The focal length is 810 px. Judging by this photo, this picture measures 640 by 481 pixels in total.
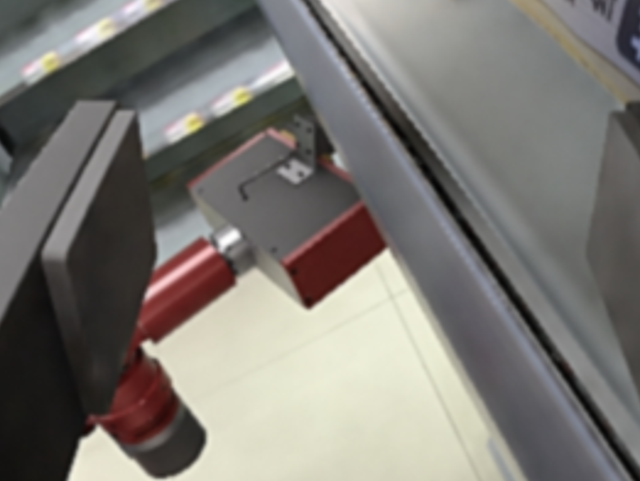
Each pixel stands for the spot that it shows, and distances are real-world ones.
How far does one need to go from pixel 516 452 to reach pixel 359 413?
1454 millimetres

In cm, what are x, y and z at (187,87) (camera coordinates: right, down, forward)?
(-31.9, -36.3, 190.2)

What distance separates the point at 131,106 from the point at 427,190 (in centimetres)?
181.1

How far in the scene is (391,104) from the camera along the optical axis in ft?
1.04

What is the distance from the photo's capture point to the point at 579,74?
0.900 feet

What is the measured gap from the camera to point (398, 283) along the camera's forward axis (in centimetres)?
183.6

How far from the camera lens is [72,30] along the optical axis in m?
1.69

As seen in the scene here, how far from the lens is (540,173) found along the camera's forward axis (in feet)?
0.82

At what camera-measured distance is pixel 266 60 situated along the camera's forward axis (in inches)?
71.37

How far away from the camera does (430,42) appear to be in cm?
33.6

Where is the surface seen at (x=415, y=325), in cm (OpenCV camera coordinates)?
(20.3, 18.2, 172.4)

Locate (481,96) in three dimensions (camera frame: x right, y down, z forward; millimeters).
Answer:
(60, -52, 292)

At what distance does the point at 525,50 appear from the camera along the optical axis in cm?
30.0

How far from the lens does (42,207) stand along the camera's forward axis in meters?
0.09

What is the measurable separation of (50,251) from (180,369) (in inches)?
75.88
